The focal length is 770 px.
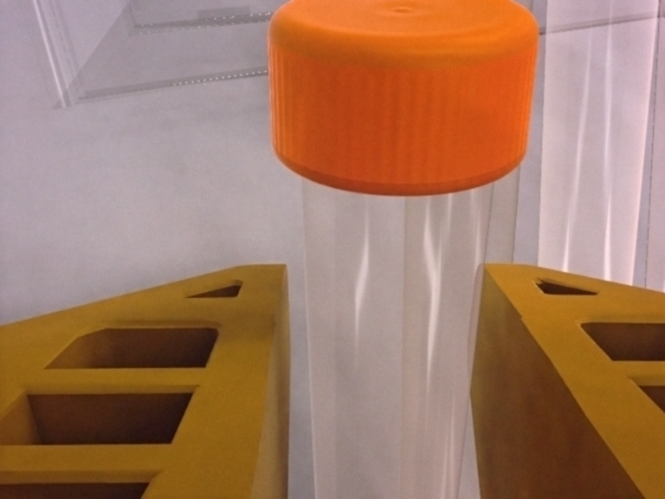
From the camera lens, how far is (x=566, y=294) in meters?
0.071

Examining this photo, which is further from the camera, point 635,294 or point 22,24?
point 22,24

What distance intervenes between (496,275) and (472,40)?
0.029 m

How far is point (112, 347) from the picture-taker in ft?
0.201

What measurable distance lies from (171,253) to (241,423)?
0.078 m

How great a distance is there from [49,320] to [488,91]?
38mm

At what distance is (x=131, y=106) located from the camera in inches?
4.63

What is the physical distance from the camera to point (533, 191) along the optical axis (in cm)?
16.0

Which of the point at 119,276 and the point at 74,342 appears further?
the point at 119,276

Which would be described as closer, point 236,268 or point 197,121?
point 236,268

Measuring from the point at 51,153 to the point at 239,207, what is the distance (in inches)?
1.17

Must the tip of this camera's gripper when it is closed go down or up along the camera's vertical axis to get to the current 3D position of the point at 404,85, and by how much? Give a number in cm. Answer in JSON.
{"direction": "up", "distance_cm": 1.6}

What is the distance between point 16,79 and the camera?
109 millimetres

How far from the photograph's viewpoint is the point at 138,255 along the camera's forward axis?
0.376 ft

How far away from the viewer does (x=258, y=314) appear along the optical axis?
2.44 inches

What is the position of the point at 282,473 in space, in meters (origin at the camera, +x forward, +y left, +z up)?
(0.067, 0.004, -0.020)

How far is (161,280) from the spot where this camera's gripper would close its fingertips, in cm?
4.4

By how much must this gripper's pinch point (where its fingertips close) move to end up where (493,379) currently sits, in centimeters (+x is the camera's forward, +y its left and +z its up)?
(-1.1, -1.0, -0.7)

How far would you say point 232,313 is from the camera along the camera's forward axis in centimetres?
6.2

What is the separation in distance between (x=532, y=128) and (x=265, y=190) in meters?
0.066

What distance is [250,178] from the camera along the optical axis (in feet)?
0.414

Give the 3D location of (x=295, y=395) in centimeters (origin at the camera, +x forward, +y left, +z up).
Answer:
(12.4, 0.6, -2.4)

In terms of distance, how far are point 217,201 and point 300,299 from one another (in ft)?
0.070

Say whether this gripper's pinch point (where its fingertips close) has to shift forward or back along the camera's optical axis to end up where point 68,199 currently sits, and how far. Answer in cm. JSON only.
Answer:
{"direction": "forward", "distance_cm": 2.6}

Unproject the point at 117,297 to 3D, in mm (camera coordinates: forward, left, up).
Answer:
(67, 19, -4)
